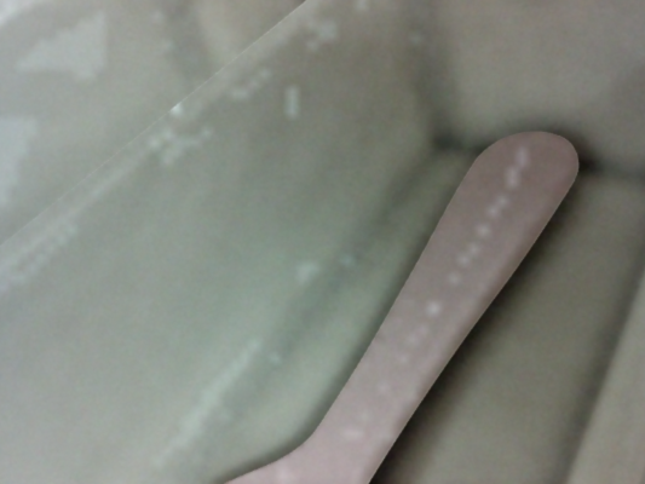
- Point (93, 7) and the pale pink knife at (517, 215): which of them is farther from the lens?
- Point (93, 7)
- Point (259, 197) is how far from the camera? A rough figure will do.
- 13 cm
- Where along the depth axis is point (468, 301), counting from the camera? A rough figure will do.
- 12 cm
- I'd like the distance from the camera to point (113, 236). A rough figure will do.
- 10 cm
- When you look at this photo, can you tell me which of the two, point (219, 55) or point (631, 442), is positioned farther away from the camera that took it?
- Point (219, 55)
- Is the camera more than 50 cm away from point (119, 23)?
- No
